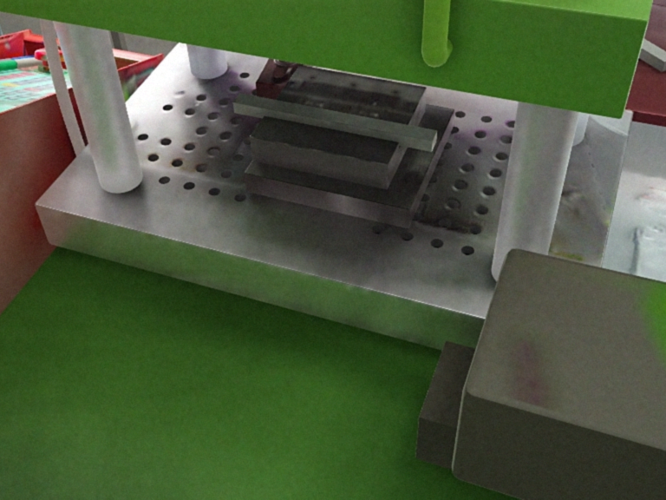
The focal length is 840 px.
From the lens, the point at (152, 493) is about 58.6 cm away.
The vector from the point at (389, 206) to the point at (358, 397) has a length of 15.7 cm.
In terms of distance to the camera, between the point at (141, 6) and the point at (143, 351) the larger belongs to the point at (143, 351).
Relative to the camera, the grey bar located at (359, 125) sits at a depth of 71.0 cm.
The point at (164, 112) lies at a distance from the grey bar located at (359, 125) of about 22.3 cm.
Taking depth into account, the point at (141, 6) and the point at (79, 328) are 28.2 cm apart.
